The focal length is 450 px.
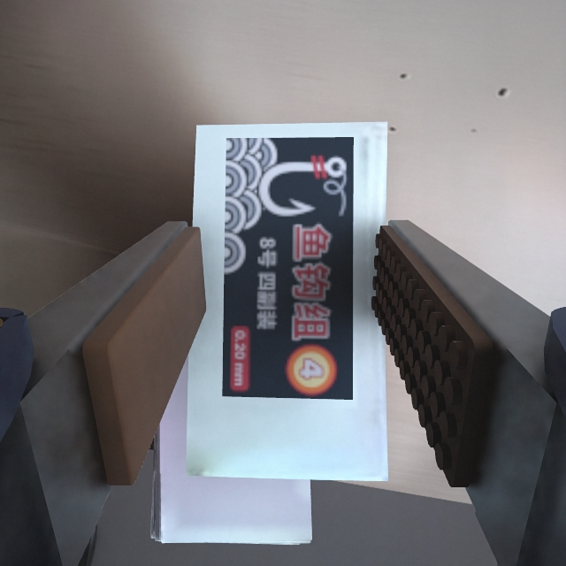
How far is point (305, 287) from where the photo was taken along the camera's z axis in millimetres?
103

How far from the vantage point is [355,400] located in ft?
0.332

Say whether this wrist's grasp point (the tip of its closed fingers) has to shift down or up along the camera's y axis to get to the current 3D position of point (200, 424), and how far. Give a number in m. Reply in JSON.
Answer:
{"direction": "down", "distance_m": 0.036}

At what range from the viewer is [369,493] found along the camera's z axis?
87.3 centimetres

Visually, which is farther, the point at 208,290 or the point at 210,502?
the point at 210,502

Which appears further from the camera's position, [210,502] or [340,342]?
[210,502]

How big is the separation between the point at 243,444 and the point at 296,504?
4.7 centimetres

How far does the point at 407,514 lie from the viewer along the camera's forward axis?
0.869m

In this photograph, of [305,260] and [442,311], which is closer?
[442,311]

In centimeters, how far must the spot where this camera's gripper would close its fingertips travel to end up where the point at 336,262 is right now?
1.1

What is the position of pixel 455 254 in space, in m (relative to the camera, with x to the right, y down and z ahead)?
(0.028, -0.005, 0.074)

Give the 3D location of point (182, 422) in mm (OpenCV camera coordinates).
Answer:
(-31, 44, 141)

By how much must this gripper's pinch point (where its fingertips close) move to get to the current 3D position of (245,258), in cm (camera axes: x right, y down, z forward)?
(-1.0, -0.3, 0.3)

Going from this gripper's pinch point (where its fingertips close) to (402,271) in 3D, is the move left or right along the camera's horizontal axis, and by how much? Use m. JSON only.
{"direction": "right", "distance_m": 0.019}

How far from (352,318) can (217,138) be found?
0.173 feet

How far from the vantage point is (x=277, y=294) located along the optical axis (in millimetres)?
103

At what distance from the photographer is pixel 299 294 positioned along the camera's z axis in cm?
10.3

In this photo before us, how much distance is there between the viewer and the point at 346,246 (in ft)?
0.338

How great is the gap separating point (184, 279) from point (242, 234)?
1.02 inches

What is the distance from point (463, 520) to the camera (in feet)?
2.845

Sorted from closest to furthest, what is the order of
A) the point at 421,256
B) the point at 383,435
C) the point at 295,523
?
the point at 421,256 → the point at 383,435 → the point at 295,523

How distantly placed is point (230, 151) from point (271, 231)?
0.070 ft

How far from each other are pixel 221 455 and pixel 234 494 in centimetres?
4.4

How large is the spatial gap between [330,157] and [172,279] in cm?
5.0

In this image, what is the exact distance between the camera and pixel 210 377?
104 mm

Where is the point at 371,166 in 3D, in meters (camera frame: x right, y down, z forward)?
(0.021, -0.027, 0.104)

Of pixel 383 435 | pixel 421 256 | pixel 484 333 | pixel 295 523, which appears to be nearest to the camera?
pixel 484 333
